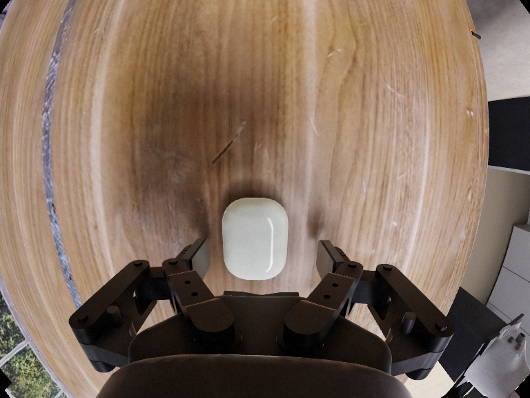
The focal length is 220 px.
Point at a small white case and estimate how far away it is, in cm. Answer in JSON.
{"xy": [250, 236], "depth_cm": 14.2}
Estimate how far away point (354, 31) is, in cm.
13.5
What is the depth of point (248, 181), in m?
0.16
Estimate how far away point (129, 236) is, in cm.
16.5
